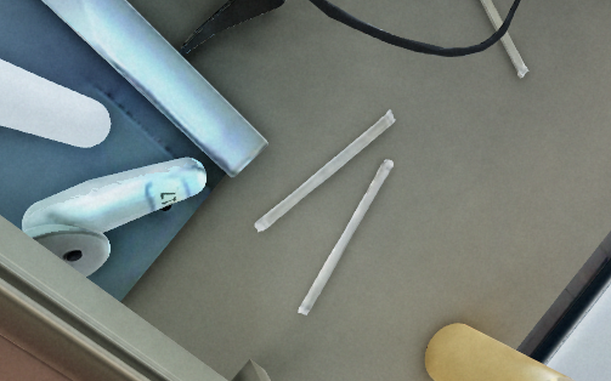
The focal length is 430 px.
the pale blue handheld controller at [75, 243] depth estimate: 248 mm.
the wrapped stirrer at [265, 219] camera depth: 341 mm.
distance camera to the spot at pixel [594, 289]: 1630 mm.
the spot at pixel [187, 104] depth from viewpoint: 279 mm.
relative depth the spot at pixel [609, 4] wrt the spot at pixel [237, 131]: 131 mm.
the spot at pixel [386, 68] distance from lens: 357 mm.
